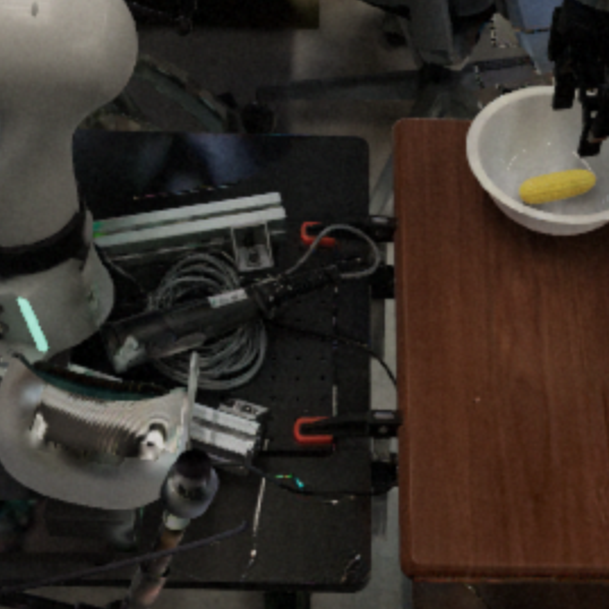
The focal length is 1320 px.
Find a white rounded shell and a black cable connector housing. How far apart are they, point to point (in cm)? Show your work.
White rounded shell: pixel (35, 433), depth ≈ 112.9 cm
Black cable connector housing: pixel (164, 329), depth ≈ 132.0 cm
Offset in the image plane ≈ 12.5 cm
Depth offset = 132.0 − 112.9 = 19.1 cm
Distance = √(offset in the image plane² + depth offset²) = √(12.5² + 19.1²) = 22.8 cm
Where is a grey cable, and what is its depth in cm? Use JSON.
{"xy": [232, 356], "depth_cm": 136.4}
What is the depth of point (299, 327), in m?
1.400
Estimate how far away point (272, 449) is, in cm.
130.9
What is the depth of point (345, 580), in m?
1.245
